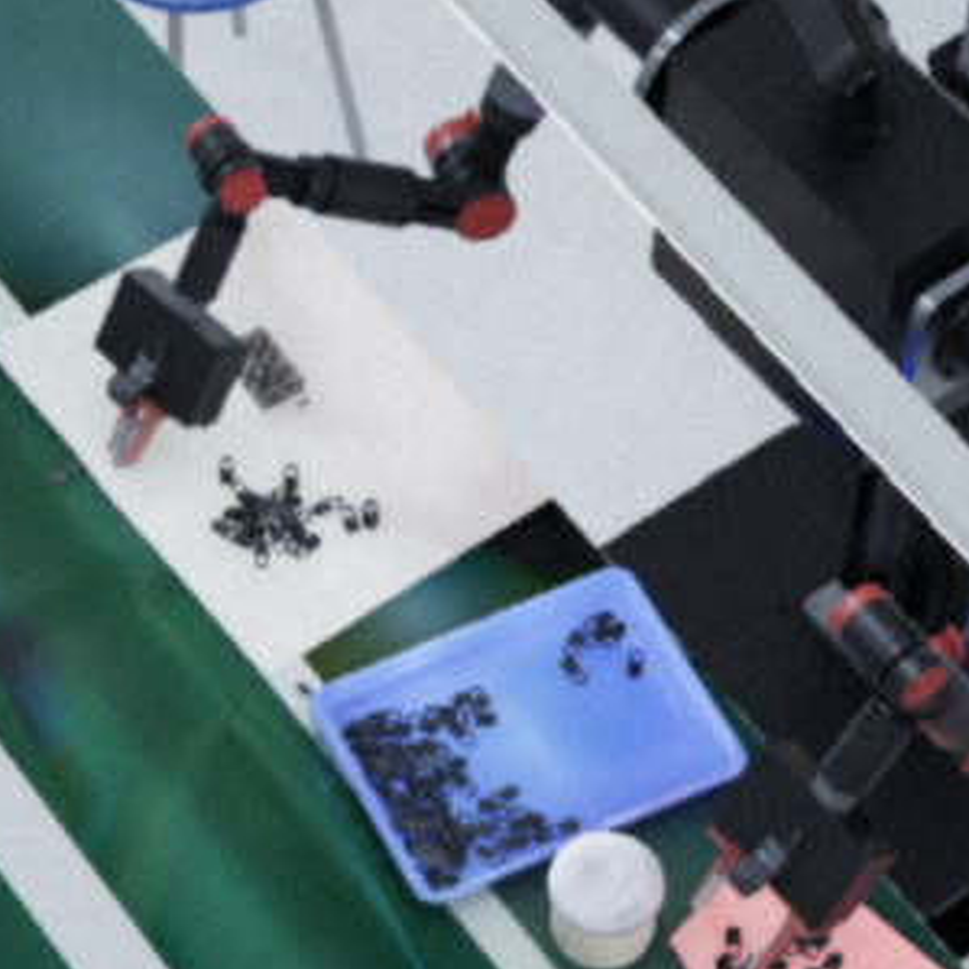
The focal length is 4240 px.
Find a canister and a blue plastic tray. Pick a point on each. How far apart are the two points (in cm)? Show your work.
Canister: at (584, 947), depth ≈ 374.4 cm
Blue plastic tray: at (614, 776), depth ≈ 387.7 cm
Offset in the image plane ≈ 15.3 cm
Depth offset = 387.7 - 374.4 = 13.3 cm
Total distance = √(offset in the image plane² + depth offset²) = √(15.3² + 13.3²) = 20.3 cm
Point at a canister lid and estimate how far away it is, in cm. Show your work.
Position in the image: (627, 899)
Edge pixels: (548, 884), (664, 884)
Span in pixels = 664 - 548 = 116 px
True span ≈ 10.2 cm
Depth = focal length · true span / span in pixels = 4240 · 10.2 / 116 = 372.8 cm
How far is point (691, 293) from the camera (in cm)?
385.4
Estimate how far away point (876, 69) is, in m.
3.501
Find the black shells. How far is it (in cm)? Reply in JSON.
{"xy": [484, 831], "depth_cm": 384.9}
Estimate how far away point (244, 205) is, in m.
3.925
